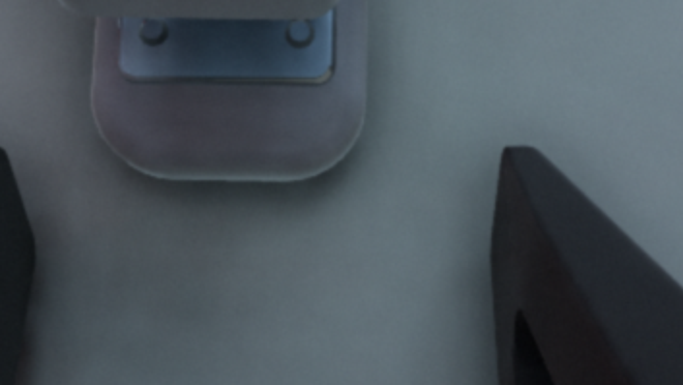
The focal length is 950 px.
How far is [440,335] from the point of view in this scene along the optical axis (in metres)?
0.095

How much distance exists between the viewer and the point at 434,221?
97 millimetres

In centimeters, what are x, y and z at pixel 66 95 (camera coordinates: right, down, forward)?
(-2.9, -1.0, 9.9)

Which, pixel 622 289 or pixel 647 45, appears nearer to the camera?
pixel 622 289

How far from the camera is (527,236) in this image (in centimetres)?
7.3

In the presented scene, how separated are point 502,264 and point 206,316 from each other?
0.030 m

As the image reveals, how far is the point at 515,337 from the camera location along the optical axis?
8.0 centimetres

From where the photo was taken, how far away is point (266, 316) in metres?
0.096

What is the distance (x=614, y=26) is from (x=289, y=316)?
0.046 m

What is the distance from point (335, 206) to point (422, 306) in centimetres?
1.3

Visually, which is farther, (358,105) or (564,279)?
(358,105)

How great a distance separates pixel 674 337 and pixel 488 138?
1.88 inches

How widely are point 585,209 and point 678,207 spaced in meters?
0.032

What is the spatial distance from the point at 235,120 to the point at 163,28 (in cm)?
1.1

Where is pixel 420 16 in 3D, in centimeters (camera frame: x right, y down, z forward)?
(0.8, -1.9, 10.1)

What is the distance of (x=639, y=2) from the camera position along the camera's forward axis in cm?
10.1

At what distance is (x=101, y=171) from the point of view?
9.8 cm

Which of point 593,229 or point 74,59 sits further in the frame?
point 74,59

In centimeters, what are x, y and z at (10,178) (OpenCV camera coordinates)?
(-3.0, -0.1, 8.8)

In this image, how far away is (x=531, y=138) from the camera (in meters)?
0.098

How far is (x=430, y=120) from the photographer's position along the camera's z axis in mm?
99
